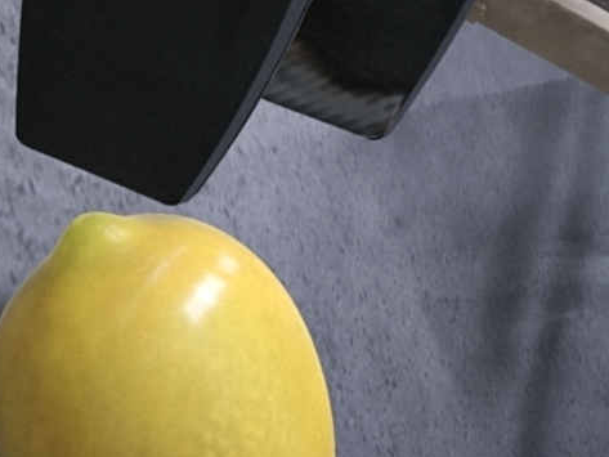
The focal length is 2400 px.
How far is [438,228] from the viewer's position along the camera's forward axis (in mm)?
760

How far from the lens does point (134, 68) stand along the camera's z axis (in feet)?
0.845

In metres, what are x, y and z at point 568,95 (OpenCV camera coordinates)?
(0.103, -0.052, 0.941)

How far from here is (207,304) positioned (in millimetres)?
452

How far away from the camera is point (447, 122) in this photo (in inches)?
31.12

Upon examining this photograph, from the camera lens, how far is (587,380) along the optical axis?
88.2cm

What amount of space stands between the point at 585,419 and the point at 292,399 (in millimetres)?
419

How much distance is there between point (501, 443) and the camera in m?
0.774

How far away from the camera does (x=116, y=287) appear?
0.448m

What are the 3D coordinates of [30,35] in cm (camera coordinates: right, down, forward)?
(-3.0, -2.1, 26.1)

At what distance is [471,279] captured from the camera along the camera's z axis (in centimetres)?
78.0

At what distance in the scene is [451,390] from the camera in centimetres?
73.9

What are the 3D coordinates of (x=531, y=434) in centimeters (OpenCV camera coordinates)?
(7.6, 6.9, 80.5)

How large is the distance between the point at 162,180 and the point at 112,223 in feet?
0.649
